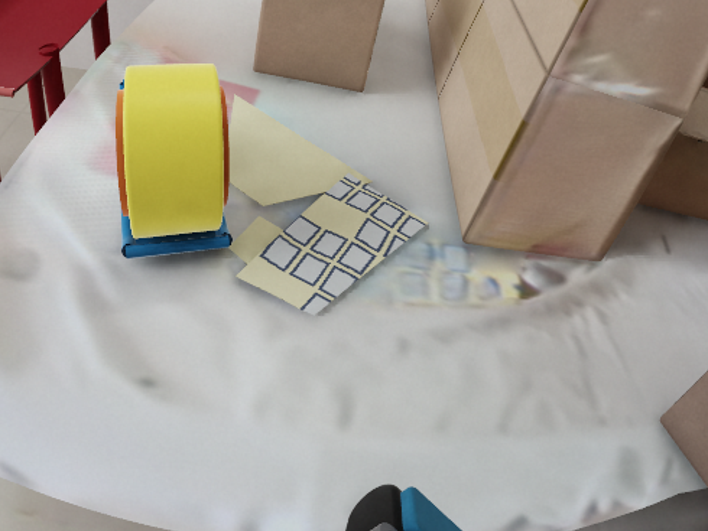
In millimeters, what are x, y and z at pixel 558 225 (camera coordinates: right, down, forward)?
(150, -29, 381)

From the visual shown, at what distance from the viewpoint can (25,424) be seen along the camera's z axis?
9.71 inches

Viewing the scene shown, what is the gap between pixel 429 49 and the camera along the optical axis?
24.97 inches

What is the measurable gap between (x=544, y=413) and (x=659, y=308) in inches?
6.41

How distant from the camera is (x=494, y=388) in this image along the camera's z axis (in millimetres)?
315

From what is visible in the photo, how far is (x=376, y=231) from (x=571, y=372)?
166 mm

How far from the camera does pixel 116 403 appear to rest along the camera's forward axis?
268 millimetres

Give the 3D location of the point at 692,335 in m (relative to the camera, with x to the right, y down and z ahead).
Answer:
(0.264, 0.062, 0.371)

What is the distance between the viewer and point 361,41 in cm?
48.1

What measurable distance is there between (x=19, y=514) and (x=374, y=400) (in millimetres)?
620

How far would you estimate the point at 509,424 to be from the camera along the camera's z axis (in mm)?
299

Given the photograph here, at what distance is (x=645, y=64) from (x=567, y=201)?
0.380 feet

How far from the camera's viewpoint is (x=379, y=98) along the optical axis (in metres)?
0.52

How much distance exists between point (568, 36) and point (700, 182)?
292 millimetres

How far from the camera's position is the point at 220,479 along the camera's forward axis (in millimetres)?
252

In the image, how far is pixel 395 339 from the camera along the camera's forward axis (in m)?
0.33

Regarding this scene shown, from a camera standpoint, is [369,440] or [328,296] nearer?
[369,440]

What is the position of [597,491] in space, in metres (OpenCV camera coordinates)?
(0.131, 0.133, 0.272)

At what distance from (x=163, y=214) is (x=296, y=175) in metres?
0.15
